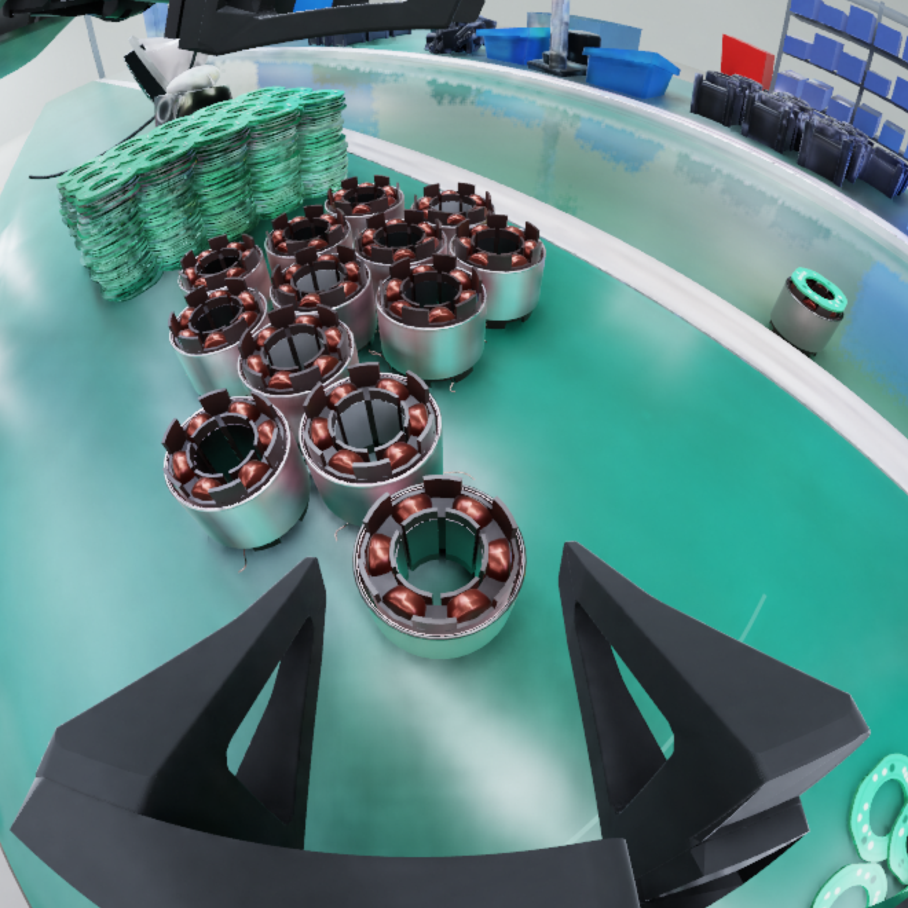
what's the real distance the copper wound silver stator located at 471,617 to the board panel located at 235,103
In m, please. approx 0.387 metres
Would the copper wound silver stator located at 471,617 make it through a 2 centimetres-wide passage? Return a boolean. False
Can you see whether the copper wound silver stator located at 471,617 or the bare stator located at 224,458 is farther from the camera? I think the bare stator.
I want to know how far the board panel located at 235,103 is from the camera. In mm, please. I'd estimate 297 millimetres.
